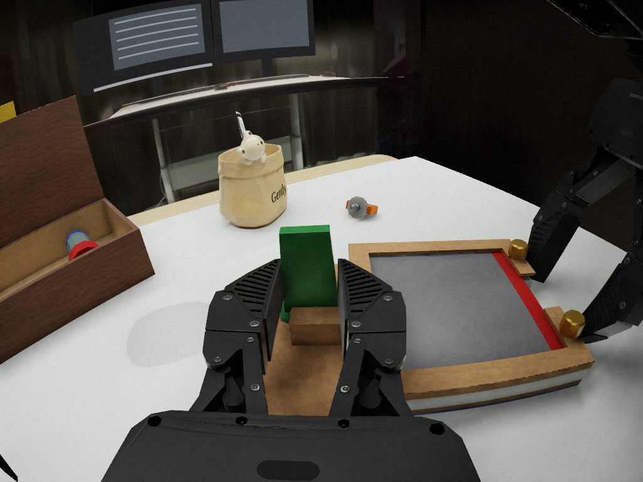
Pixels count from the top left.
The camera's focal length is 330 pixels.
The estimated distance from the spot at [622, 29] to the green block at [313, 251] is 232 millimetres.
The wooden-framed board at [545, 376] is at a depth of 148 millimetres.
The nearer to the camera, of the spot at [368, 425] and the brass-gold peg at [573, 320], is the spot at [368, 425].
A string stretched from the spot at [364, 349] to the wooden-framed board at [545, 376] would measure 121 millimetres.
